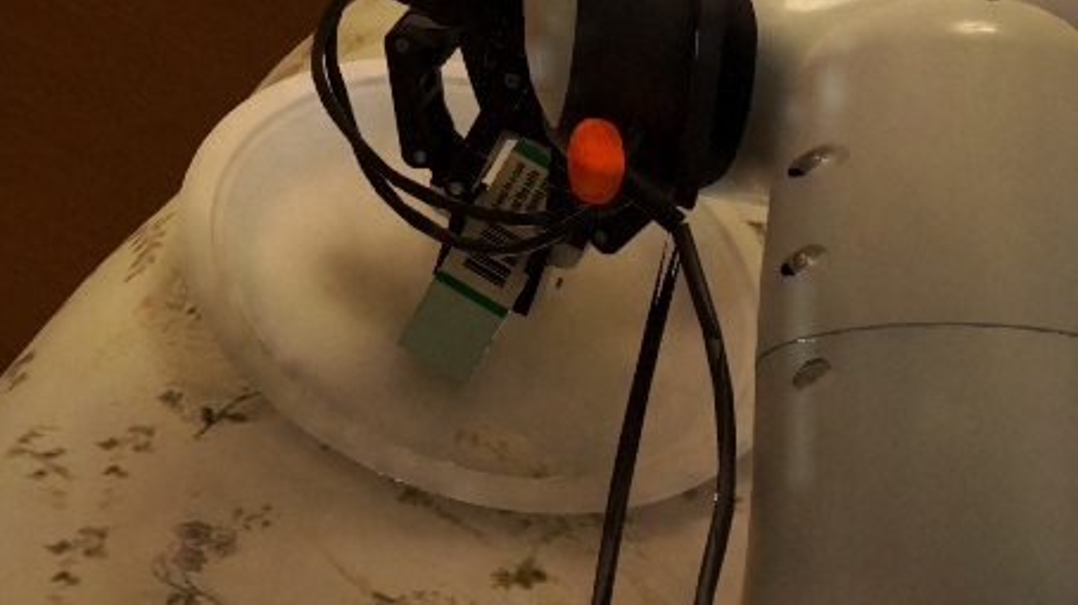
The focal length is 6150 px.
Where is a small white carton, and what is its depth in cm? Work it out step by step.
Location: (473, 281)
Edge pixels: (432, 282), (502, 323)
Apparent span = √((502 - 432)² + (323 - 282)²) = 81 px
Physical span ≈ 3.2 cm
Depth = focal length · physical span / apparent span = 6150 · 3.2 / 81 = 243.0 cm
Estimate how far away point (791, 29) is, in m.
1.761
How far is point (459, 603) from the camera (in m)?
2.352
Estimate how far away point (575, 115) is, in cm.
179.4
